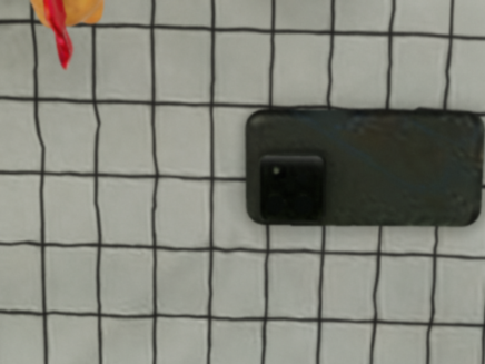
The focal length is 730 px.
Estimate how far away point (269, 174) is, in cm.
46.9
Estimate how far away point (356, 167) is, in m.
0.471
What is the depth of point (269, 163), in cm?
46.8
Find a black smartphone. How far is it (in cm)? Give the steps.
Position in the image: (344, 182)
Endpoints: (246, 167), (482, 168)
Size in pixels = √((482 - 246)² + (168 - 167)²) = 236 px
Actual size ≈ 15.4 cm
Depth = focal length · actual size / size in pixels = 730 · 15.4 / 236 = 47.6 cm
